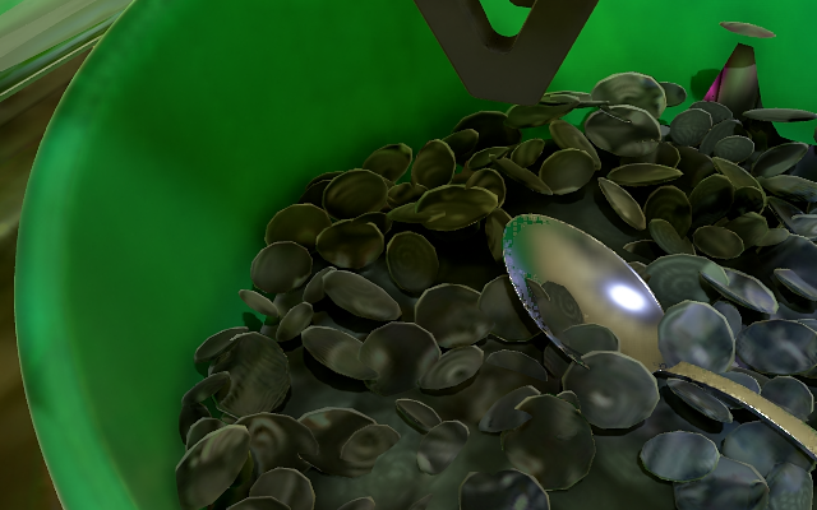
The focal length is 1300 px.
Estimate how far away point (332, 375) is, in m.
0.368
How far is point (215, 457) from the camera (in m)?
0.324
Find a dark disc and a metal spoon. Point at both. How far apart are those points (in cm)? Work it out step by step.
Dark disc: pixel (333, 249), depth ≈ 39.8 cm
Metal spoon: pixel (529, 237), depth ≈ 36.9 cm
Offset in the image plane ≈ 5.7 cm
Depth offset = 39.8 - 36.9 = 2.9 cm
Distance = √(offset in the image plane² + depth offset²) = √(5.7² + 2.9²) = 6.4 cm
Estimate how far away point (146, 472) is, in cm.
29.5
